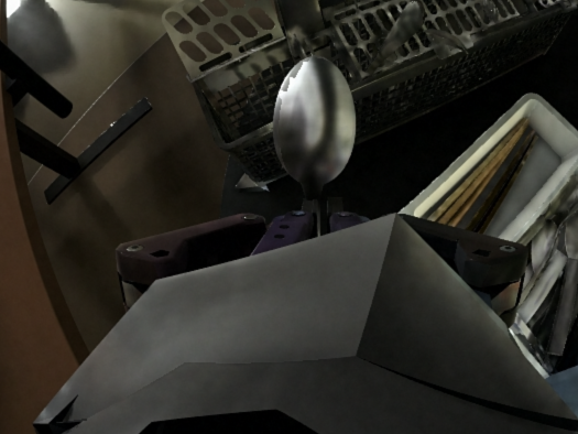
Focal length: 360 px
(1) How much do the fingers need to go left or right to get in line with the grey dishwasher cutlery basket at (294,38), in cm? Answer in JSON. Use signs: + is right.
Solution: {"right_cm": -2.4}
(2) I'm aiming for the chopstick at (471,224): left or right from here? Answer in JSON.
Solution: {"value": "right"}
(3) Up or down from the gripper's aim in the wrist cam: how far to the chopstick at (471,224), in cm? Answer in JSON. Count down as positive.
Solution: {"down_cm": 5.8}
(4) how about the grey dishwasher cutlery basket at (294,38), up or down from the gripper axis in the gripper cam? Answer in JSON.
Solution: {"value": "up"}
